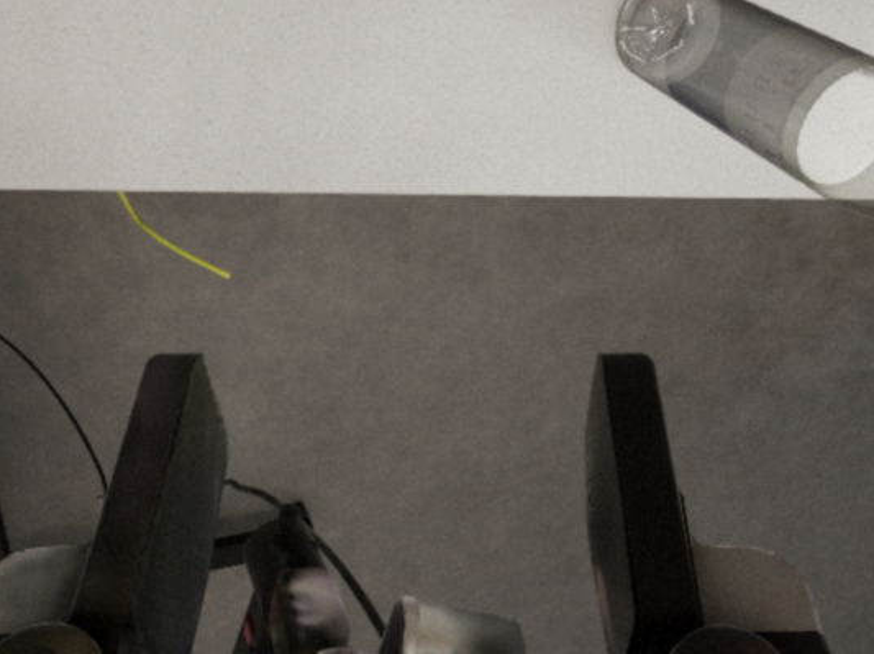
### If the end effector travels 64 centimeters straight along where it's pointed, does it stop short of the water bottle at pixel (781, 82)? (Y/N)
N

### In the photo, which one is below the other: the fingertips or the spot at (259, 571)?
In the photo, the spot at (259, 571) is below the fingertips.

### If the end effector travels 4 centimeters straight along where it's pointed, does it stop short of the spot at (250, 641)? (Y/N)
Y

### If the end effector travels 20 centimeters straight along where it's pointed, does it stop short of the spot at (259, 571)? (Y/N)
N

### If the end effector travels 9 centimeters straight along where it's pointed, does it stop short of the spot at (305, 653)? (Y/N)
N

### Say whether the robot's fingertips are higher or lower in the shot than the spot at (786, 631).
In the shot, the robot's fingertips appear higher than the spot at (786, 631).

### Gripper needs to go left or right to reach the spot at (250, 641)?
The answer is left.

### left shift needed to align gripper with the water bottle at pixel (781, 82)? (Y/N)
N

